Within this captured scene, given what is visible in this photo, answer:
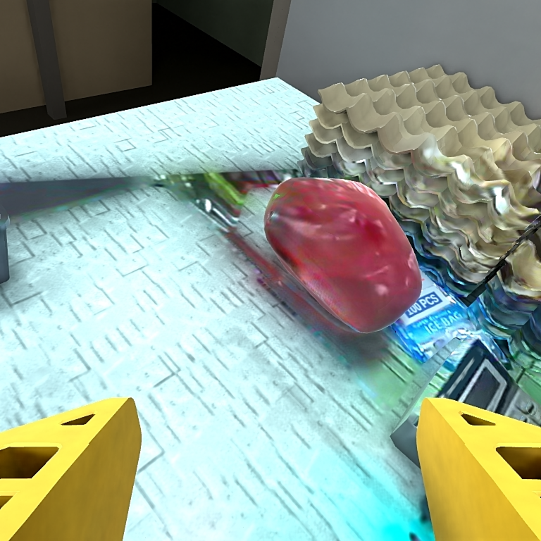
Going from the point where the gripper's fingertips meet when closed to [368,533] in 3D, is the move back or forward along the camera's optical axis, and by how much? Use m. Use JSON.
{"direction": "forward", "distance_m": 0.217}

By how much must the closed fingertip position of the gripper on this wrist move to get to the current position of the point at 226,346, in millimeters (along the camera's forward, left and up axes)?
(302, 43, -40)

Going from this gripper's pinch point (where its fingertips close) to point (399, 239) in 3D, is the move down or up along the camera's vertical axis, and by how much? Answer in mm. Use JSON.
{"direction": "up", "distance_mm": 60}

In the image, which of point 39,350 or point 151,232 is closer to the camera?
point 39,350

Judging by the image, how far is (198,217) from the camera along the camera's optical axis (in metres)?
0.510

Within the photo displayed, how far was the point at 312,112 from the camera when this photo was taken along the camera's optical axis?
76.8 cm

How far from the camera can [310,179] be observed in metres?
0.437

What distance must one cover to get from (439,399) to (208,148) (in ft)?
1.908

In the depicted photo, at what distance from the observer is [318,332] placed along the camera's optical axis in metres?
0.426

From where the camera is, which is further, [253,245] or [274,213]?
[253,245]

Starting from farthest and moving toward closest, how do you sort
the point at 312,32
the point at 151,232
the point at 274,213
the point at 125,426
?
the point at 312,32 → the point at 151,232 → the point at 274,213 → the point at 125,426

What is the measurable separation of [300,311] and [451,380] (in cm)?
15.5

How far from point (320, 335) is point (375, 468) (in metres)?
0.130

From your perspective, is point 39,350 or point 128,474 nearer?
point 128,474

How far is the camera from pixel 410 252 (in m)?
0.401

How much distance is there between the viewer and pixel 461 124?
0.534 meters

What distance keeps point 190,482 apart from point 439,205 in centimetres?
38.3

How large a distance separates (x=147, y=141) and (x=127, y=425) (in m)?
0.574

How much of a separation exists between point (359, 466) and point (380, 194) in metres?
0.327

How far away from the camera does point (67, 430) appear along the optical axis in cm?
7.4

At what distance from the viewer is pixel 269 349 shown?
402mm

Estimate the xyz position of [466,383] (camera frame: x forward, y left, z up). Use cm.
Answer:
(37.7, -17.5, -10.1)

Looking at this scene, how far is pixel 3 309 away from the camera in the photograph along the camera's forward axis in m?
0.374

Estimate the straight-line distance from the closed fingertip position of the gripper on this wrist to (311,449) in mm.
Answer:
278

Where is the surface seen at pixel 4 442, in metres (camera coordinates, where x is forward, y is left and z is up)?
(0.070, 0.044, -0.028)

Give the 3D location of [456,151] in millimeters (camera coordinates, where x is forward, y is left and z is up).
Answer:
(505, -222, 142)

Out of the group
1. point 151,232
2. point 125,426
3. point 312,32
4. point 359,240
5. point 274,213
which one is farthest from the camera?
point 312,32
